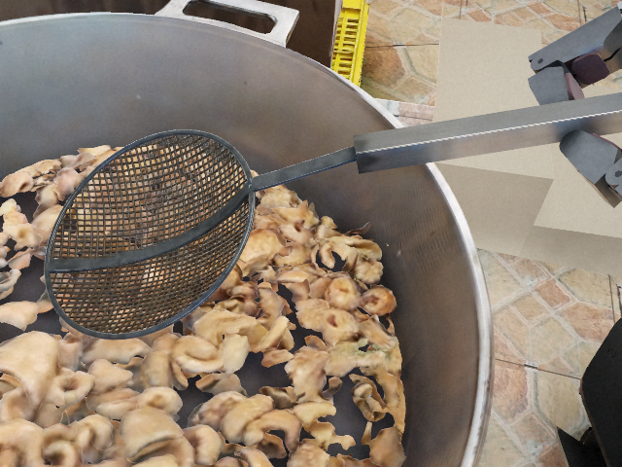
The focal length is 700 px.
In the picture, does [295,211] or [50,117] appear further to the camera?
[50,117]

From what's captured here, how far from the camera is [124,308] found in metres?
0.551

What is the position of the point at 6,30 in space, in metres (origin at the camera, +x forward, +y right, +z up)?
(0.649, -0.284, 0.189)

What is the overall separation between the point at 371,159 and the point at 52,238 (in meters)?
0.282

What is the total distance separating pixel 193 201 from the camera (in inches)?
23.21

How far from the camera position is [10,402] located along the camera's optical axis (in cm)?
49.9

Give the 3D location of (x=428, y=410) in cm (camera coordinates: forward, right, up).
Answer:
(49.8, 8.4, -12.6)

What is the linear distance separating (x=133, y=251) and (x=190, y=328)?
0.268 feet

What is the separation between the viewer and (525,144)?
0.515 meters

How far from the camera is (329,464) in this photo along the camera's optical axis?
1.661 feet

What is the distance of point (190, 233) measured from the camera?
58.1 centimetres

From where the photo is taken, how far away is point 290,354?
0.551 meters

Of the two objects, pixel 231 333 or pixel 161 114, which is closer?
pixel 231 333

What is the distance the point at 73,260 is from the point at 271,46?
0.849 ft

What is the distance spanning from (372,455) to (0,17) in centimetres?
67.0

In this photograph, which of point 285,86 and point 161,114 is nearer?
point 285,86

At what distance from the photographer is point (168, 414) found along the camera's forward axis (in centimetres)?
50.3

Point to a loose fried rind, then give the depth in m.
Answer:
(134, 423), 0.493 m

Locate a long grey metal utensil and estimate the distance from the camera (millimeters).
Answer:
[507, 129], 504 millimeters
